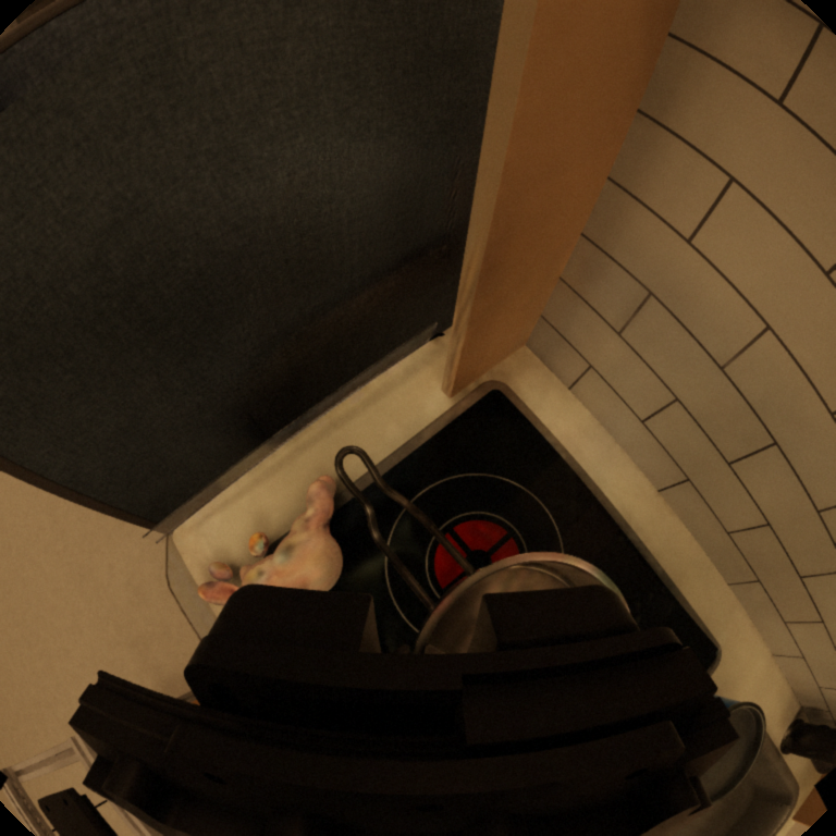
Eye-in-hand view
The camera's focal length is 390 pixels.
[request] how far is the pink plush toy off the gripper centerline, left or right? Report lengths in centimeters.
[reply] Roughly 5.7 centimeters to the left for the pink plush toy.
[request] To point directly at the pink plush toy, which way does the arm need to shift in the wrist camera view, upward or downward?
[reply] Shift up.
